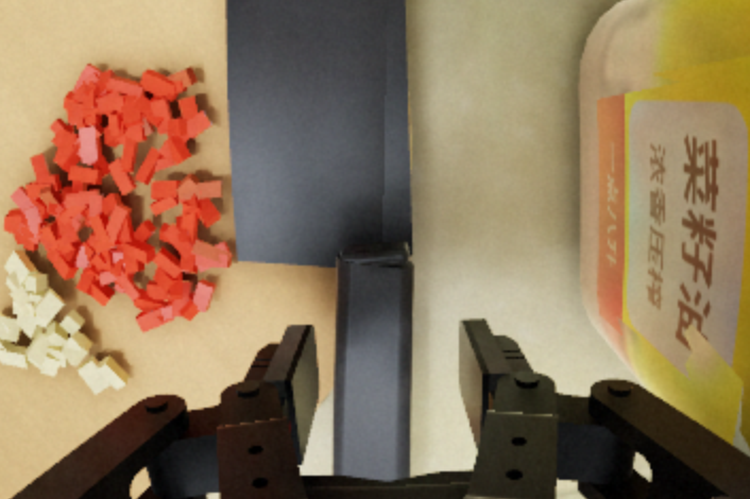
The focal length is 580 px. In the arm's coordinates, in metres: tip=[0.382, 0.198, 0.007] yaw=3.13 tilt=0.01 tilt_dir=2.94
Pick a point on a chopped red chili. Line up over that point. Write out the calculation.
Chopped red chili: at (134, 126)
Spot straight below the gripper: (386, 325)
Error right in the picture ≈ -0.078 m
Error up in the picture ≈ 0.066 m
Picture right, in the arm's axes = (cos(yaw), sin(yaw)) = (cos(3.13), sin(3.13)) = (-1.000, 0.012)
Picture up, in the arm's axes = (-sin(yaw), cos(yaw)) = (-0.012, -1.000)
Move = error right · picture right + error up · picture up = -0.078 · (-1.000, 0.012) + 0.066 · (-0.012, -1.000) = (0.077, -0.067) m
New position = tip + move = (0.382, 0.198) + (0.077, -0.067) = (0.459, 0.131) m
Distance to move = √(0.077² + (-0.067)²) = 0.102 m
Lined up to begin with (within 0.02 m)? 0.102 ≥ 0.02, so no
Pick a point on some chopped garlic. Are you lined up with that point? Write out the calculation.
Chopped garlic: at (58, 353)
Spot straight below the gripper: (386, 325)
Error right in the picture ≈ -0.121 m
Error up in the picture ≈ -0.009 m
Picture right, in the arm's axes = (cos(yaw), sin(yaw)) = (cos(3.13), sin(3.13)) = (-1.000, 0.012)
Picture up, in the arm's axes = (-sin(yaw), cos(yaw)) = (-0.012, -1.000)
Move = error right · picture right + error up · picture up = -0.121 · (-1.000, 0.012) + (-0.009) · (-0.012, -1.000) = (0.121, 0.008) m
New position = tip + move = (0.382, 0.198) + (0.121, 0.008) = (0.503, 0.206) m
Distance to move = √(0.121² + 0.008²) = 0.121 m
Lined up (within 0.02 m)? 0.121 ≥ 0.02, so no
